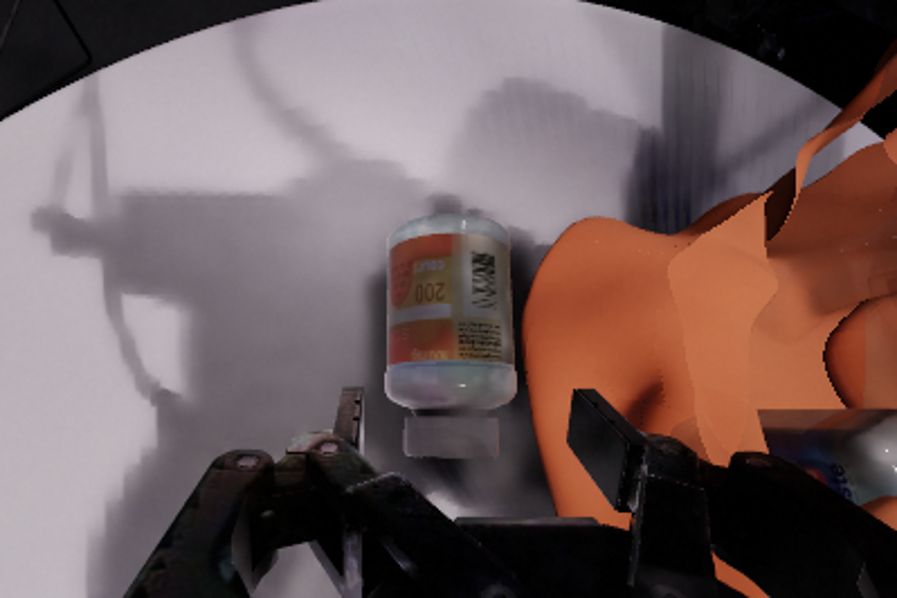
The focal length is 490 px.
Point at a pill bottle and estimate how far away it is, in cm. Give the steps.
Location: (439, 270)
Endpoints: (450, 214), (450, 417)
Size in the image = 417 − 214 = 203 px
Real size ≈ 8.1 cm
Distance = focal length × real size / size in the image = 490 × 8.1 / 203 = 19.6 cm
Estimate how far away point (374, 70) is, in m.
0.267
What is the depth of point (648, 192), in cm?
29.6
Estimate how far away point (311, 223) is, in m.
0.240
